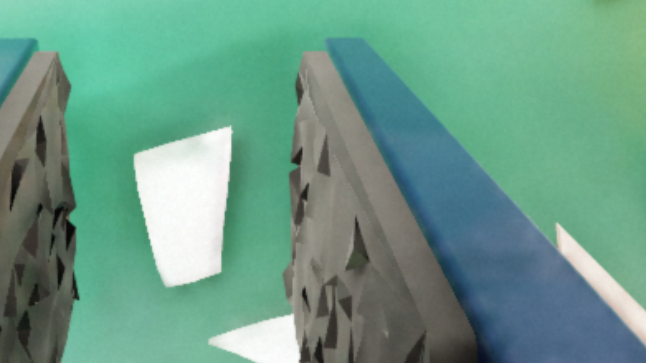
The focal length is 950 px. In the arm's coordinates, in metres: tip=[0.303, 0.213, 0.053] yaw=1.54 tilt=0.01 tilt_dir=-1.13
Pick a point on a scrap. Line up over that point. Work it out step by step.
Scrap: at (185, 182)
Spot straight below the gripper: (183, 146)
Offset right in the picture: about 0.000 m
Offset up in the picture: about -0.003 m
Picture right, in the arm's axes = (cos(yaw), sin(yaw)) = (cos(1.54), sin(1.54)) = (0.031, 1.000)
Picture up, in the arm's axes = (-sin(yaw), cos(yaw)) = (-1.000, 0.031)
Move = offset right * picture right + offset up * picture up = 0.000 * (0.031, 1.000) + (-0.003) * (-1.000, 0.031) = (0.003, 0.000) m
Target = tip + move = (0.303, 0.213) + (0.003, 0.000) = (0.306, 0.213) m
Distance to move = sqrt(0.003^2 + 0.000^2) = 0.003 m
Lined up already (within 0.02 m)? 0.003 < 0.02, so yes
